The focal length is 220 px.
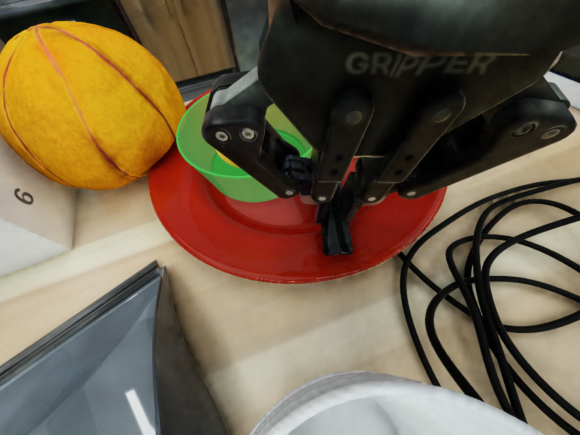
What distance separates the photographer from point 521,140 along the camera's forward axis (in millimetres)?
84

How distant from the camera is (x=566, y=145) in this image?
218mm

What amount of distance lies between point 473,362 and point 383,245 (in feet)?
0.270

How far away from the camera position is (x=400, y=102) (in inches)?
2.79

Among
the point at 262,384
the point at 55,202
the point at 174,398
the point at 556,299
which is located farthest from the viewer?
the point at 55,202

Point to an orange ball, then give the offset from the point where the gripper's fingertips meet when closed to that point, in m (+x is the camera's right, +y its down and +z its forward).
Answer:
(92,90), offset (-0.162, -0.081, -0.030)

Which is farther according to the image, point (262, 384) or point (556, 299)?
point (556, 299)

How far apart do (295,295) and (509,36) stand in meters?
0.150

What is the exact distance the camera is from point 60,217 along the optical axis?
180 mm

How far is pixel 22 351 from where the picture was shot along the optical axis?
139 mm

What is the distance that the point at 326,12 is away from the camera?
0.124 ft

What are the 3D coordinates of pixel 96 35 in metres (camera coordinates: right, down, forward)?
(-0.134, -0.125, 0.142)

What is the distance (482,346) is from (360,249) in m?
0.077

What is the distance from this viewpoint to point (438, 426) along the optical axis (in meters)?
0.065

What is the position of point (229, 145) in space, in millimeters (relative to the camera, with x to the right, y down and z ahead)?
(-24, -28, 83)

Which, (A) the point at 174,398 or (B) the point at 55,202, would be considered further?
(B) the point at 55,202

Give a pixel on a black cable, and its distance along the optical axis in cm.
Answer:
(487, 306), 13.5 cm

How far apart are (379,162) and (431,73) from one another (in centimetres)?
3.9

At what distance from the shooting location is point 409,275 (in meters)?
0.162
